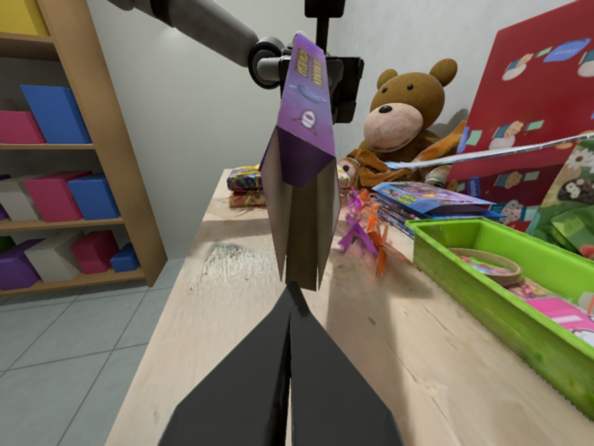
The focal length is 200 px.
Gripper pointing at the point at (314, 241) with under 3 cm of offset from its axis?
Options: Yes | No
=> Yes
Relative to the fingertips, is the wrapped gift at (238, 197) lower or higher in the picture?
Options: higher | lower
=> higher
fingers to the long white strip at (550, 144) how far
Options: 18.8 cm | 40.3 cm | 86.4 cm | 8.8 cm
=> 40.3 cm
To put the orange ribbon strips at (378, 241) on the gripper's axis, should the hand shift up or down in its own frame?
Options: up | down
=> down
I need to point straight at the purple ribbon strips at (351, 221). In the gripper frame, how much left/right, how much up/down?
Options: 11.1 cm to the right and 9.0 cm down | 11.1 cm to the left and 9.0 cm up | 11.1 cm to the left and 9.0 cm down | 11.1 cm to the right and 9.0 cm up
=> 11.1 cm to the right and 9.0 cm down
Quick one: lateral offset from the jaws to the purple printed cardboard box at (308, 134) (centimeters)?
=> 0.7 cm to the right.
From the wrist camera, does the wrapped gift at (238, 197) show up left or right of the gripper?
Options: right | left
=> left
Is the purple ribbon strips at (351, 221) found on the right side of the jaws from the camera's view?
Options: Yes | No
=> Yes
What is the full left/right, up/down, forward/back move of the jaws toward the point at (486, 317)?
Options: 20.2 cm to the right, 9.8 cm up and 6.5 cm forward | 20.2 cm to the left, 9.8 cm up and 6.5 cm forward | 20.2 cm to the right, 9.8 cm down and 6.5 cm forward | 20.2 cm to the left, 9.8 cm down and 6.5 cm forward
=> 20.2 cm to the right, 9.8 cm down and 6.5 cm forward
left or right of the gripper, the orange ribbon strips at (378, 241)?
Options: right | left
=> right
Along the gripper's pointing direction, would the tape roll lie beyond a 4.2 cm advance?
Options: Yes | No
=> Yes
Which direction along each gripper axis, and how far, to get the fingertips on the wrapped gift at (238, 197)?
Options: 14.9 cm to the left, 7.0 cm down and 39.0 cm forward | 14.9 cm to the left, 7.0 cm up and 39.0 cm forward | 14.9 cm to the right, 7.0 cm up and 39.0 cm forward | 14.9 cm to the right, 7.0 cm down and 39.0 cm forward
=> 14.9 cm to the left, 7.0 cm down and 39.0 cm forward
